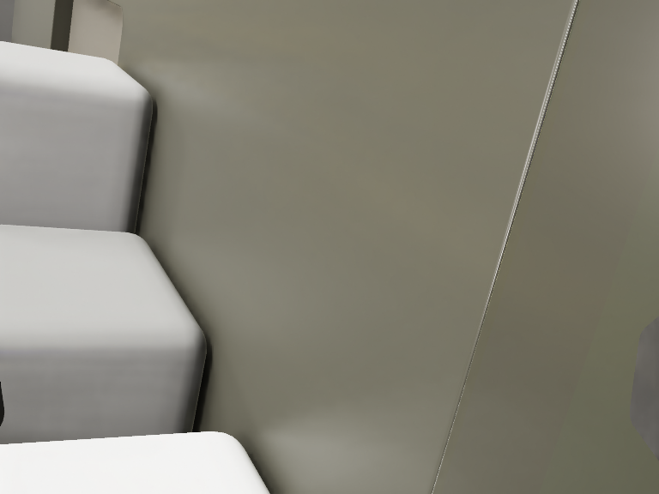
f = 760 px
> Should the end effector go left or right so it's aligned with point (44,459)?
left
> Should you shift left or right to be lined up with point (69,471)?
left
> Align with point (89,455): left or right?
left
